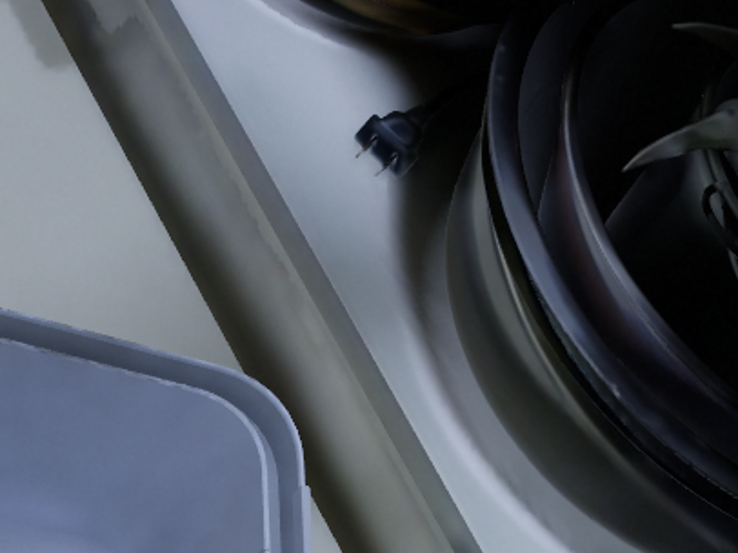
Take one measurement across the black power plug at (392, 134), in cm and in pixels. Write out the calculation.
Actual span ~ 3.0 cm
Edge pixels: (372, 114), (417, 159)
Span in the image = sqrt((417 - 372)**2 + (159 - 114)**2) = 64 px
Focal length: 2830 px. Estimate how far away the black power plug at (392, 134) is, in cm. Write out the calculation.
Depth = focal length * actual span / span in the image = 2830 * 3.0 / 64 = 132.7 cm
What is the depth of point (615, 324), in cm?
124.0
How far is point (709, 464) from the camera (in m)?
1.19
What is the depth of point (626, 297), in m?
1.22
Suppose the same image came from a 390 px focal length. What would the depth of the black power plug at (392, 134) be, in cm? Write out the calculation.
Depth = focal length * actual span / span in the image = 390 * 3.0 / 64 = 18.3 cm
